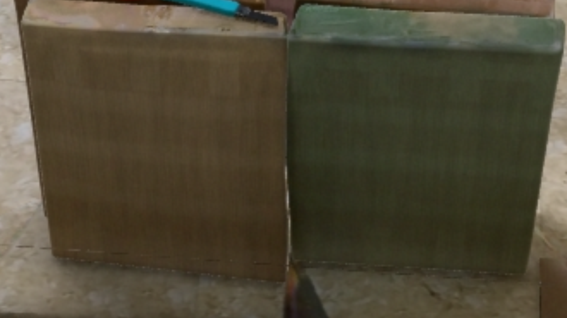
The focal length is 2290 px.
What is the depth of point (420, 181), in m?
3.790
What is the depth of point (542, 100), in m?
3.584
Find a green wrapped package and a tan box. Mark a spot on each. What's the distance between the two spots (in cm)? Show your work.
Green wrapped package: at (399, 157), depth: about 374.0 cm
Tan box: at (152, 150), depth: about 374.1 cm
Offset in the image plane: about 40.5 cm
Depth offset = 374.1 - 374.0 = 0.1 cm
Total distance = sqrt(offset in the image plane^2 + depth offset^2) = sqrt(40.5^2 + 0.1^2) = 40.5 cm
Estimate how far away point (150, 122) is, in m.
3.685
